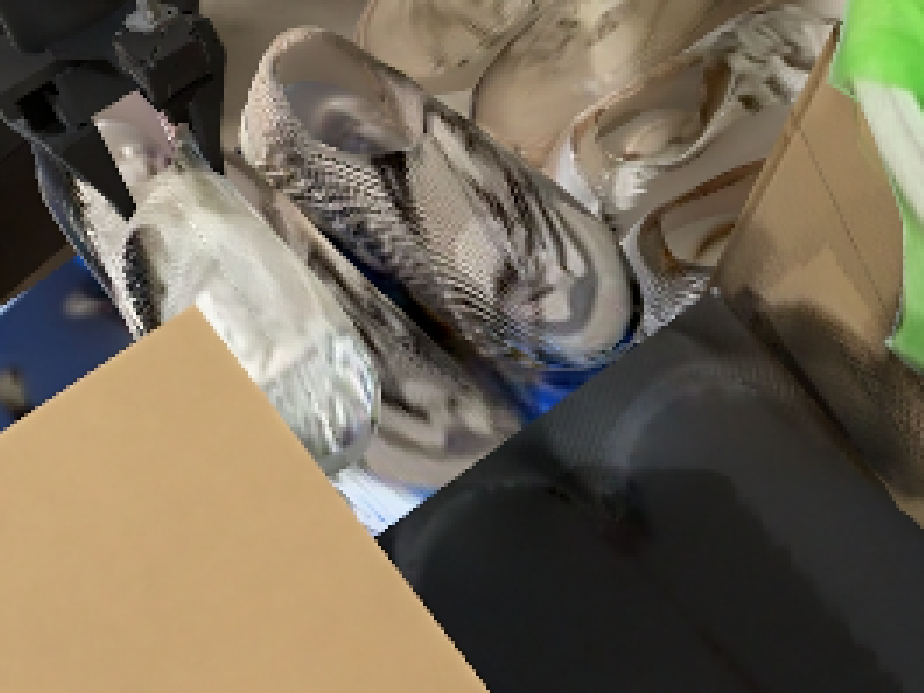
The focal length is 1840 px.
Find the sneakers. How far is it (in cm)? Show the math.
Pixel: (379, 134)
Edge pixels: (393, 272), (493, 139)
Apparent size = √((493 − 393)² + (272 − 139)²) = 166 px
Physical size ≈ 8.8 cm
Depth = focal length × physical size / apparent size = 1840 × 8.8 / 166 = 97.5 cm
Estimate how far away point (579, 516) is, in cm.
70.4
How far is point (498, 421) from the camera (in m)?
0.94
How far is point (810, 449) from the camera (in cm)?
72.0
